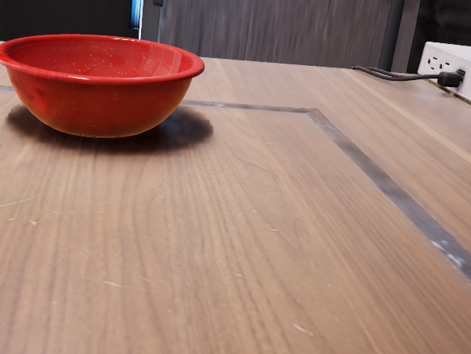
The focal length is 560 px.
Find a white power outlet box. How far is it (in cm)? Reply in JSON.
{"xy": [446, 59], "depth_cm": 67.6}
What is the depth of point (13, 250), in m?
0.269
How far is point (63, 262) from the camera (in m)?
0.263
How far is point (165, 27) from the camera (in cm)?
193.3
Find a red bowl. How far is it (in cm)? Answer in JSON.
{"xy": [138, 79], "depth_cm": 37.7}
